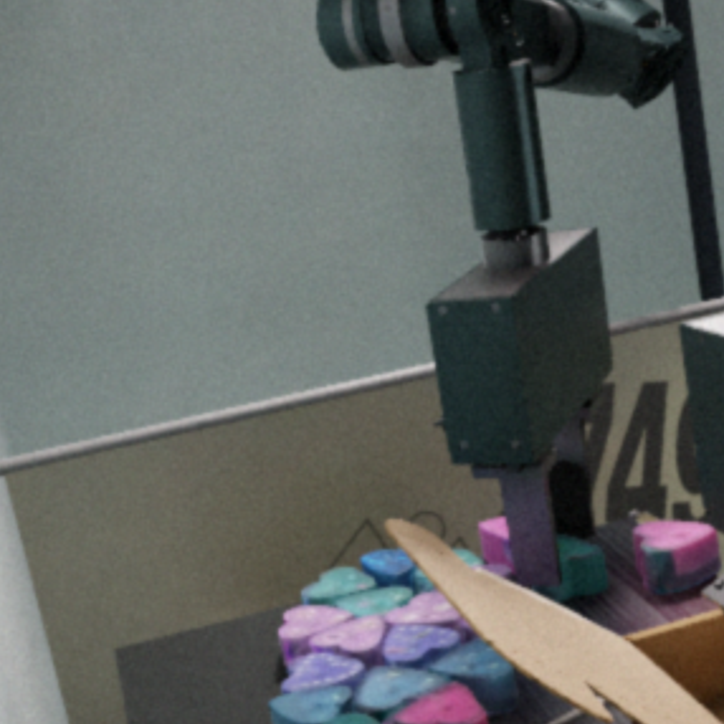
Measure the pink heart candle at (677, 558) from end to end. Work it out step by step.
Real size ≈ 4.8 cm
Edges: (636, 558), (721, 558)
Size in pixels = 721 - 636 = 85 px
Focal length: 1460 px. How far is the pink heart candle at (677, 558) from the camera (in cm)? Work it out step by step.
Depth = focal length * real size / size in pixels = 1460 * 4.8 / 85 = 82.4 cm
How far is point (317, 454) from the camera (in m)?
0.939
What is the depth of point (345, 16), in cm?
72.3
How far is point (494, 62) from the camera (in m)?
0.705
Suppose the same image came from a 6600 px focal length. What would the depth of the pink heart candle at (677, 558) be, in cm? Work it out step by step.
Depth = focal length * real size / size in pixels = 6600 * 4.8 / 85 = 372.7 cm
